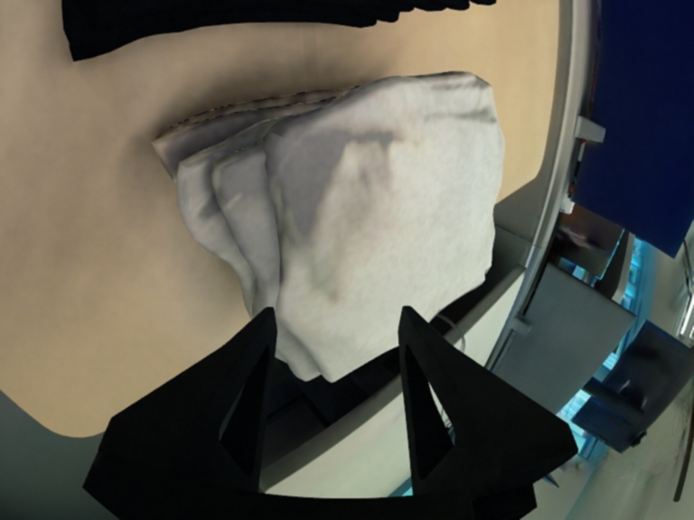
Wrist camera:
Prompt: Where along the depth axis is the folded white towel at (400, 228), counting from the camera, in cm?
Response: 15.2 cm

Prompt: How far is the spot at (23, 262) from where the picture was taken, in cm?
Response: 10.2 cm

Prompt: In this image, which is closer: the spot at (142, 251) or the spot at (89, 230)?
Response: The spot at (89, 230)

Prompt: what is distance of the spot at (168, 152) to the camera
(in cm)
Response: 11.7 cm

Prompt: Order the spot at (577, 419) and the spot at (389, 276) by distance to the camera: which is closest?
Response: The spot at (389, 276)

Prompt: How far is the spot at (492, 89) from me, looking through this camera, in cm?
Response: 14.1 cm

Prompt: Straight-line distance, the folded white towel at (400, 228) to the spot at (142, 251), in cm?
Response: 15.2 cm

